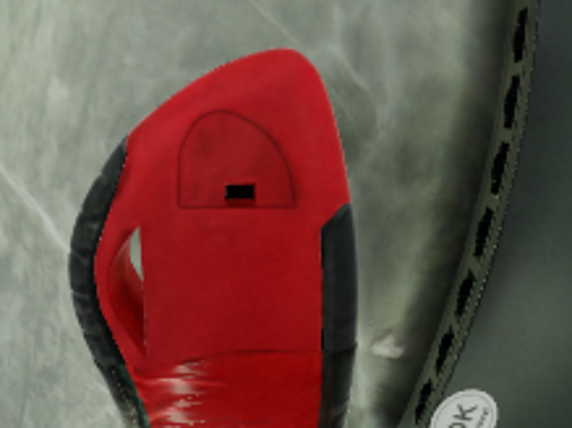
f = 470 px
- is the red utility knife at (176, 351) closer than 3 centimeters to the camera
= no
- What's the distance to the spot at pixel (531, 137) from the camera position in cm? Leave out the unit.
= 8
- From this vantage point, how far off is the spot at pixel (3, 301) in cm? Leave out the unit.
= 15
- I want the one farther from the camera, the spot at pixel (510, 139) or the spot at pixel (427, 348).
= spot at pixel (427, 348)
